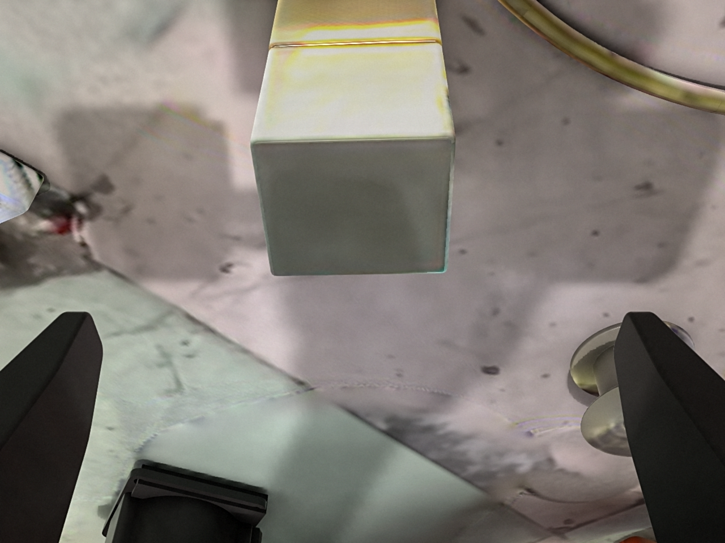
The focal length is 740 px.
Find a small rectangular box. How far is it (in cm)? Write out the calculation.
Location: (370, 131)
Edge pixels: (251, 138), (455, 138)
Size in the image = 455 - 251 = 204 px
Physical size ≈ 3.6 cm
Distance from the camera = focal length · physical size / size in the image = 740 · 3.6 / 204 = 13.1 cm
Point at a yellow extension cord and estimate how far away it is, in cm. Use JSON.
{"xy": [583, 54], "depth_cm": 19.1}
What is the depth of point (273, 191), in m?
0.138
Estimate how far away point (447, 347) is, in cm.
28.2
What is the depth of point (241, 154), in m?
0.222
